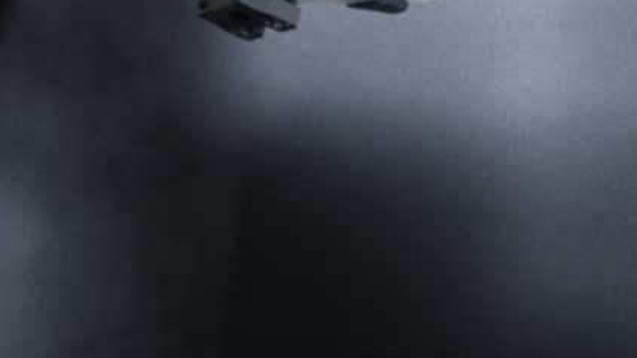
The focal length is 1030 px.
What's the depth to the point at (102, 144), in millimeters?
Answer:
717 mm, roughly.
How far is the point at (495, 85) located from the point at (47, 123), in millimeters?
Answer:
Just about 315 mm.
Between the point at (218, 179) and the point at (288, 355), what's the distance, in millimeters?
Answer:
It comes to 128 mm.
